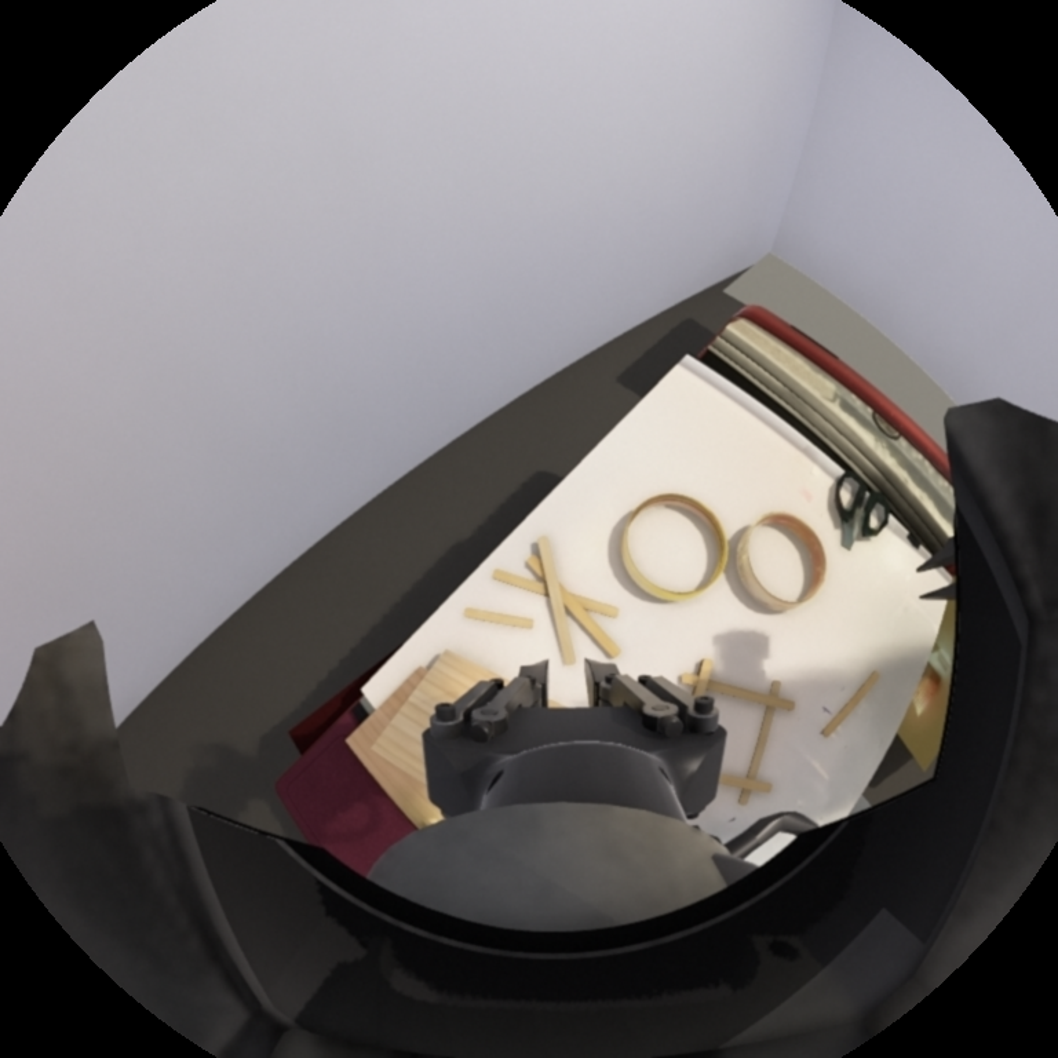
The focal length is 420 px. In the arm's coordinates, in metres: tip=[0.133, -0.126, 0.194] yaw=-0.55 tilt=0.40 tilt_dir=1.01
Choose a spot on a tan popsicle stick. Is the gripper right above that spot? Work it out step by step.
Tan popsicle stick: at (555, 593)
Where the gripper would land: (562, 676)
Error right in the image ≈ -0.005 m
Error up in the image ≈ 0.070 m
Image right, in the arm's axes = (cos(yaw), sin(yaw)) = (cos(-0.55), sin(-0.55)) = (0.853, -0.523)
Image up, in the arm's axes = (-sin(yaw), cos(yaw)) = (0.523, 0.853)
Move = error right × image right + error up × image up = -0.005 × (0.853, -0.523) + 0.070 × (0.523, 0.853) = (0.032, 0.062) m
Goal = tip + move = (0.133, -0.126) + (0.032, 0.062) = (0.165, -0.064) m
Distance to move = √(0.032² + 0.062²) = 0.070 m
Lined up (within 0.02 m)? 0.070 ≥ 0.02, so no
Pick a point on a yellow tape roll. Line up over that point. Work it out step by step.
Yellow tape roll: at (718, 532)
Where the gripper would land: (562, 676)
Error right in the image ≈ 0.145 m
Error up in the image ≈ 0.119 m
Image right, in the arm's axes = (cos(yaw), sin(yaw)) = (cos(-0.55), sin(-0.55)) = (0.853, -0.523)
Image up, in the arm's axes = (-sin(yaw), cos(yaw)) = (0.523, 0.853)
Move = error right × image right + error up × image up = 0.145 × (0.853, -0.523) + 0.119 × (0.523, 0.853) = (0.186, 0.026) m
Goal = tip + move = (0.133, -0.126) + (0.186, 0.026) = (0.319, -0.100) m
Distance to move = √(0.186² + 0.026²) = 0.188 m
Lined up before the move (within 0.02 m)? 0.188 ≥ 0.02, so no
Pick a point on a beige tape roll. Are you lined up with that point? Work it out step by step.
Beige tape roll: at (816, 547)
Where the gripper would land: (562, 676)
Error right in the image ≈ 0.249 m
Error up in the image ≈ 0.100 m
Image right, in the arm's axes = (cos(yaw), sin(yaw)) = (cos(-0.55), sin(-0.55)) = (0.853, -0.523)
Image up, in the arm's axes = (-sin(yaw), cos(yaw)) = (0.523, 0.853)
Move = error right × image right + error up × image up = 0.249 × (0.853, -0.523) + 0.100 × (0.523, 0.853) = (0.265, -0.045) m
Goal = tip + move = (0.133, -0.126) + (0.265, -0.045) = (0.398, -0.171) m
Distance to move = √(0.265² + (-0.045)²) = 0.269 m
Lined up (within 0.02 m)? 0.269 ≥ 0.02, so no
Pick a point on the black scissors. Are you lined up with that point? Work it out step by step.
Black scissors: at (847, 524)
Where the gripper would land: (562, 676)
Error right in the image ≈ 0.310 m
Error up in the image ≈ 0.129 m
Image right, in the arm's axes = (cos(yaw), sin(yaw)) = (cos(-0.55), sin(-0.55)) = (0.853, -0.523)
Image up, in the arm's axes = (-sin(yaw), cos(yaw)) = (0.523, 0.853)
Move = error right × image right + error up × image up = 0.310 × (0.853, -0.523) + 0.129 × (0.523, 0.853) = (0.332, -0.052) m
Goal = tip + move = (0.133, -0.126) + (0.332, -0.052) = (0.465, -0.178) m
Distance to move = √(0.332² + (-0.052)²) = 0.336 m
Lined up (within 0.02 m)? 0.336 ≥ 0.02, so no
